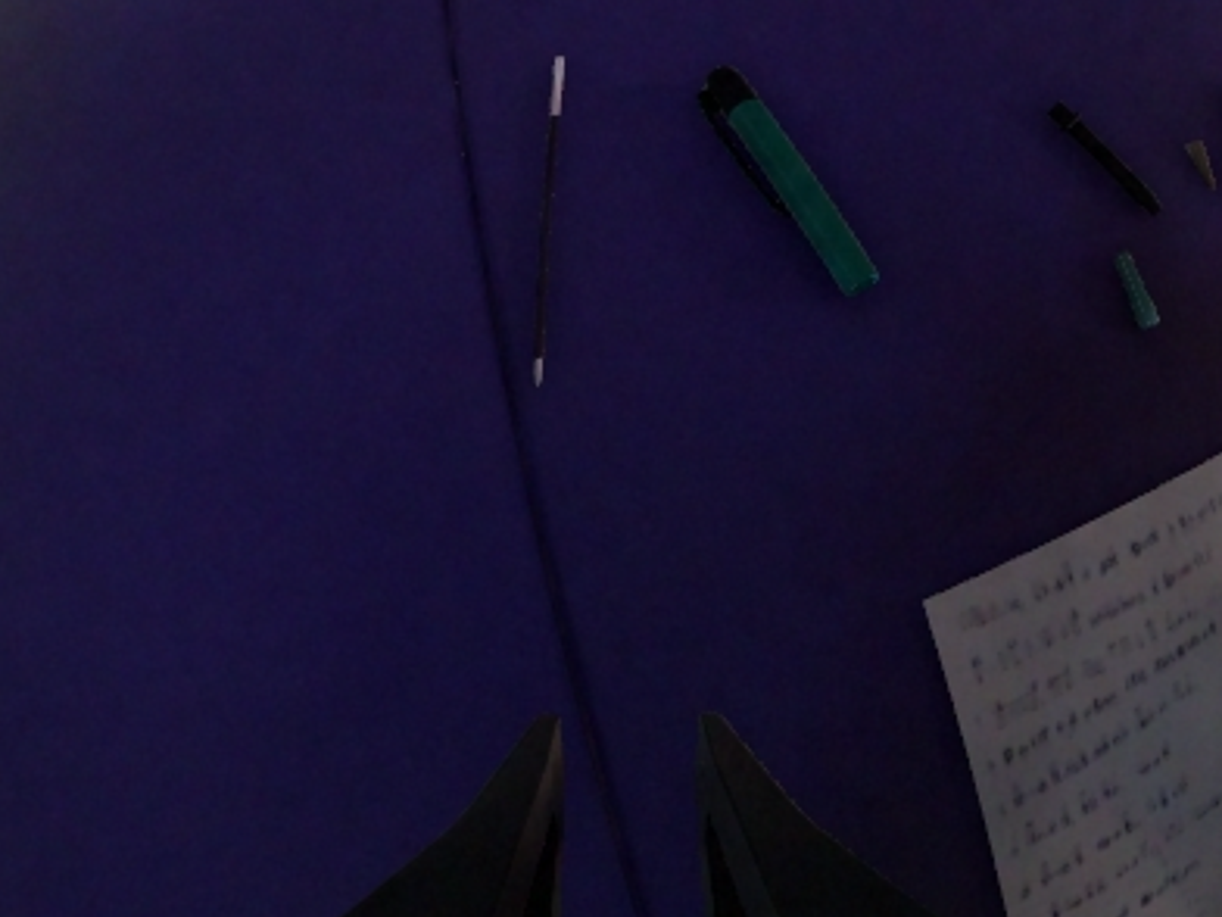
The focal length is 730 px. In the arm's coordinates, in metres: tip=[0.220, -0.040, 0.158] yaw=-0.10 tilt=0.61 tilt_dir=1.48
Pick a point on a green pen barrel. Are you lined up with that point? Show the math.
Green pen barrel: pixel (774, 154)
Where the gripper would land, going straight down: (628, 697)
Gap right in the image: about 0.038 m
Gap up in the image: about 0.141 m
Image right, in the arm's axes = (cos(yaw), sin(yaw)) = (cos(-0.10), sin(-0.10)) = (0.995, -0.100)
Image up, in the arm's axes = (-sin(yaw), cos(yaw)) = (0.100, 0.995)
Move = gap right * image right + gap up * image up = 0.038 * (0.995, -0.100) + 0.141 * (0.100, 0.995) = (0.052, 0.136) m
New position = tip + move = (0.220, -0.040) + (0.052, 0.136) = (0.272, 0.096) m
Length of the move = sqrt(0.052^2 + 0.136^2) = 0.146 m
Lined up (within 0.02 m)? 0.146 >= 0.02, so no
